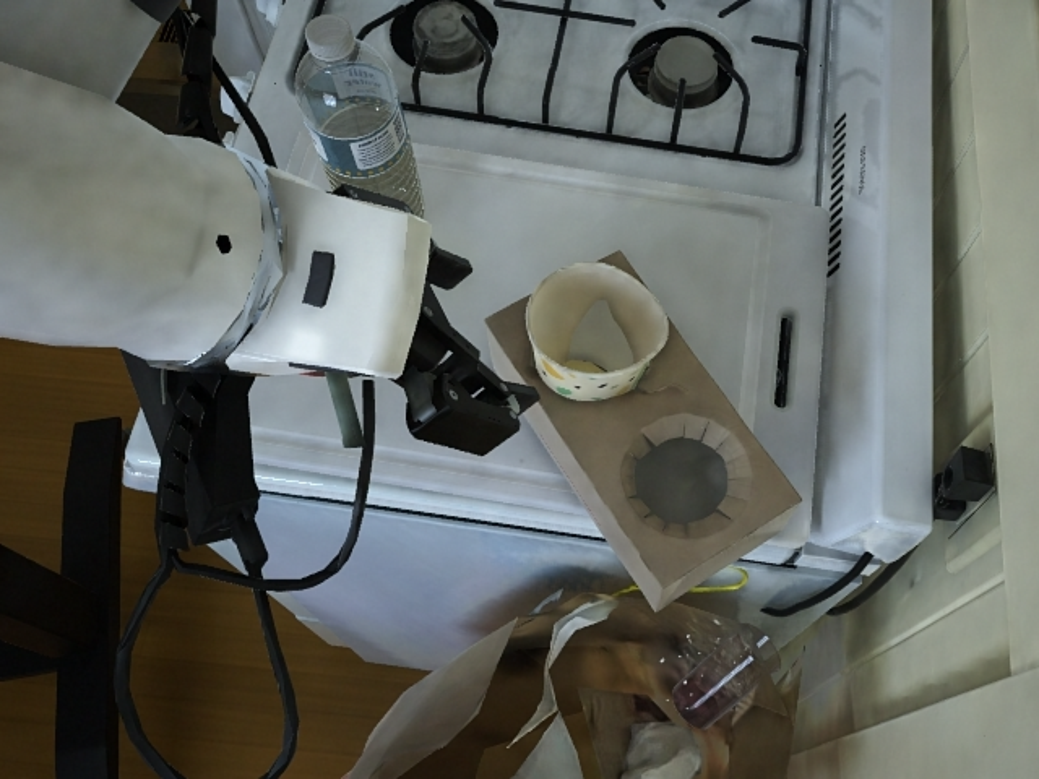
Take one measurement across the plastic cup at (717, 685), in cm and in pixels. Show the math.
Actual size ≈ 4.6 cm
Edges: (699, 663), (734, 705)
Size in the image = √((734 - 699)² + (705 - 663)²) = 55 px
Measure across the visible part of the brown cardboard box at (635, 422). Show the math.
Actual size ≈ 12.0 cm
Edges: (562, 473), (708, 373)
Size in the image = √((708 - 562)² + (473 - 373)²) = 177 px
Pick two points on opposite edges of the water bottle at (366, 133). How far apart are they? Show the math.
Actual size ≈ 6.2 cm
Edges: (315, 147), (405, 123)
Size in the image = √((405 - 315)² + (147 - 123)²) = 93 px
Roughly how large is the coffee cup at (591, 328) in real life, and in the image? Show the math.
Actual size ≈ 9.0 cm
Edges: (550, 387), (629, 274)
Size in the image = √((629 - 550)² + (387 - 274)²) = 138 px
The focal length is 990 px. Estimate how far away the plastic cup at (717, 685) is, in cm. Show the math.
Depth = focal length · actual size / size in the image = 990 · 4.6 / 55 = 82.8 cm
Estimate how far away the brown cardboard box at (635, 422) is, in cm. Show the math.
Depth = focal length · actual size / size in the image = 990 · 12.0 / 177 = 67.1 cm
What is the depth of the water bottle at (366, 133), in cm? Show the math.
Depth = focal length · actual size / size in the image = 990 · 6.2 / 93 = 66.0 cm
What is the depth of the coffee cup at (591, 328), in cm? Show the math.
Depth = focal length · actual size / size in the image = 990 · 9.0 / 138 = 64.6 cm
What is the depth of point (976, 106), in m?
0.67
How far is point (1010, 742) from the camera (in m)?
0.51
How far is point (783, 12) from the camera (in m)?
0.98
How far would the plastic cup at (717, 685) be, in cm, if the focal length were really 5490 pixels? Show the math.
Depth = focal length · actual size / size in the image = 5490 · 4.6 / 55 = 459.2 cm
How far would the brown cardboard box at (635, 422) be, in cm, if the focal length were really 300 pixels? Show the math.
Depth = focal length · actual size / size in the image = 300 · 12.0 / 177 = 20.3 cm
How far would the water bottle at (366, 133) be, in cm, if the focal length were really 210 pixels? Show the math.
Depth = focal length · actual size / size in the image = 210 · 6.2 / 93 = 14.0 cm
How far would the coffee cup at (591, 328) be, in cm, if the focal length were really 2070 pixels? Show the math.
Depth = focal length · actual size / size in the image = 2070 · 9.0 / 138 = 135.0 cm
